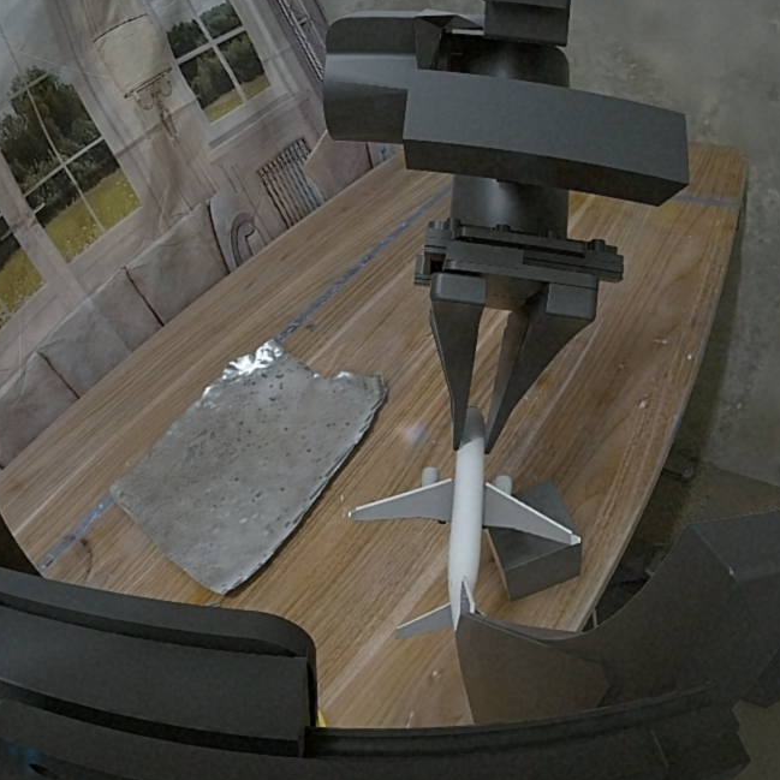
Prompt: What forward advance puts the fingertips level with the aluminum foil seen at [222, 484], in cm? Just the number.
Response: 31.0

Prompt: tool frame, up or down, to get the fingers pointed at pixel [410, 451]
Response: down

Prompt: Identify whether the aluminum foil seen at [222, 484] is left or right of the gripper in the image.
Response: left

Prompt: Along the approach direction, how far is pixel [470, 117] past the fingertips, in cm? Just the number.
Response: 4.8

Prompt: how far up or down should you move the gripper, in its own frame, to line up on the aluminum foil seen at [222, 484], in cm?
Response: 16.4 down

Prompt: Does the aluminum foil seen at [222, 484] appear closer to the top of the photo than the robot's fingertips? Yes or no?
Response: Yes.

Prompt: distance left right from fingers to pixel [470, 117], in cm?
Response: 3.8 to the right

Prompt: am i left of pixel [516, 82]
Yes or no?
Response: Yes.

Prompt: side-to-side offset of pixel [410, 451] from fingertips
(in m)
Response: 0.051 to the right

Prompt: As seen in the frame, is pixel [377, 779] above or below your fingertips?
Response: Below.

